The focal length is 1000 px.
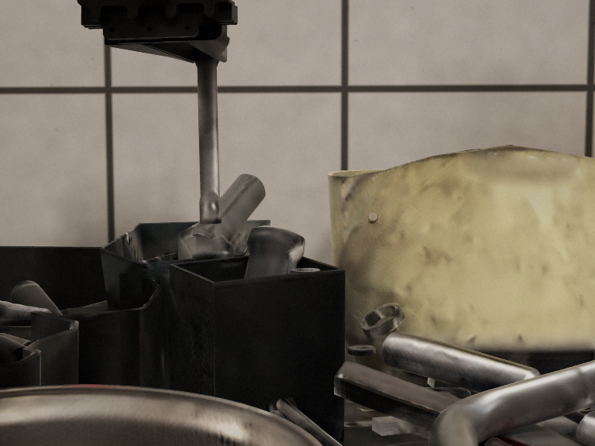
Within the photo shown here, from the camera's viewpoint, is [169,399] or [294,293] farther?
[294,293]

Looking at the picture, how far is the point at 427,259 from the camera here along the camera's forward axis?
2.024 ft

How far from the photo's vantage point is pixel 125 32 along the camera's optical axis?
0.502 meters

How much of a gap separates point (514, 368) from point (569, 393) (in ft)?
0.130

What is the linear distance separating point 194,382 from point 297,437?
11.14 inches

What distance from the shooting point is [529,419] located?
48.6 cm

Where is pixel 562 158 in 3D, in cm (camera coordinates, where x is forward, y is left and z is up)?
(61.8, -16.4, 4.0)

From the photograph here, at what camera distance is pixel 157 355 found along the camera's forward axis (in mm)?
593

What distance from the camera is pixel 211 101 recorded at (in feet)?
1.914

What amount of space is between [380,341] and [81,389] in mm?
316

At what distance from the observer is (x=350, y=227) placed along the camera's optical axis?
2.175 ft

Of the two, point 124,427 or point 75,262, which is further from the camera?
point 75,262

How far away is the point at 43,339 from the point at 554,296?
324mm

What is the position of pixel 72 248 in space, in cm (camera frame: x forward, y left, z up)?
(75.4, 17.1, -2.0)

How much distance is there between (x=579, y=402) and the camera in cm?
49.5

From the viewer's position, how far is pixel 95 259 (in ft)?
2.473

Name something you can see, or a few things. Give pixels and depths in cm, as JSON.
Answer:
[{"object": "chrome handlebar", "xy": [569, 383], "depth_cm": 49.4}, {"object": "long extension bar", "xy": [207, 210], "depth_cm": 58.7}]
